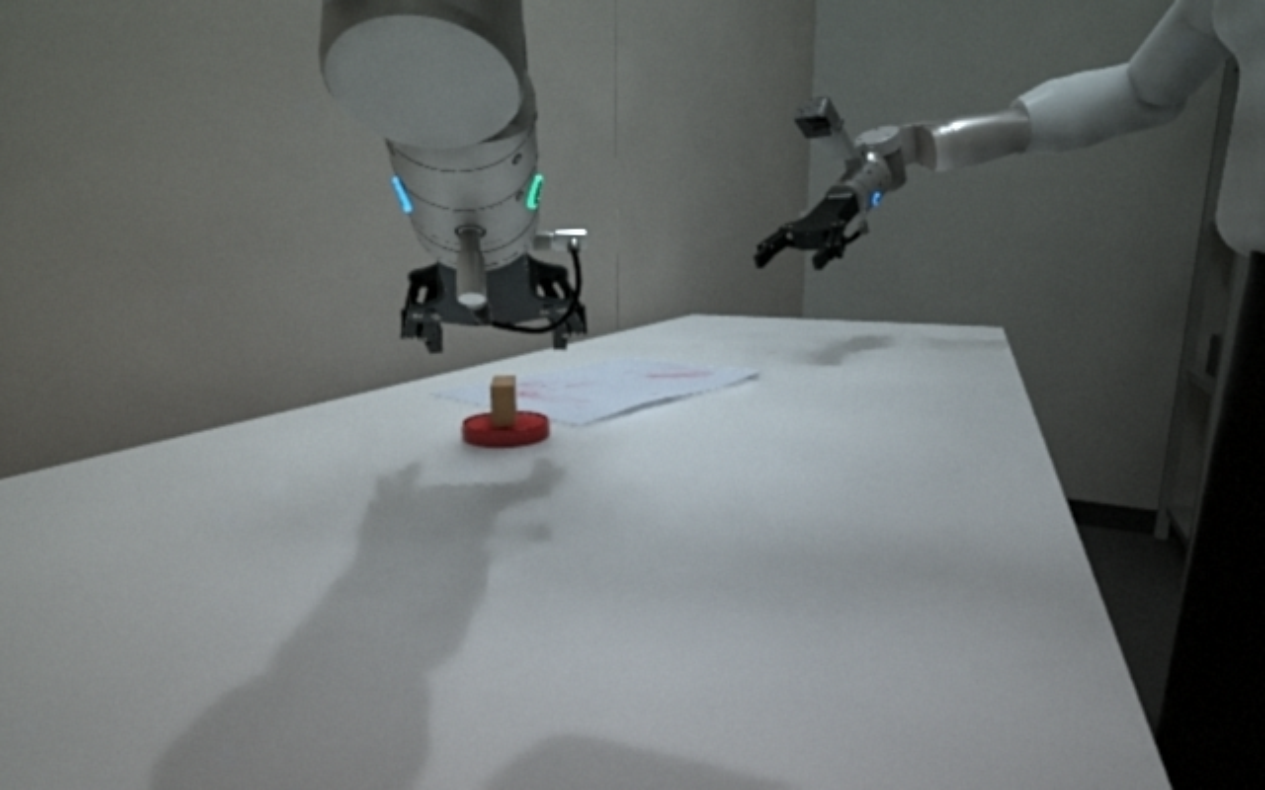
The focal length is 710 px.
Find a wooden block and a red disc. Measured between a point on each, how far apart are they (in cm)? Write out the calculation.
Wooden block: at (503, 390), depth ≈ 49.9 cm
Red disc: at (506, 437), depth ≈ 49.6 cm
Difference across the image ≈ 3.3 cm
Depth difference = 49.9 - 49.6 = 0.3 cm
Total distance = √(difference across the image² + depth difference²) = √(3.3² + 0.3²) = 3.3 cm
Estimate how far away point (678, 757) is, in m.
0.196
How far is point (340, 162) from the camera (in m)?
0.668
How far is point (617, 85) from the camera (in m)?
1.157
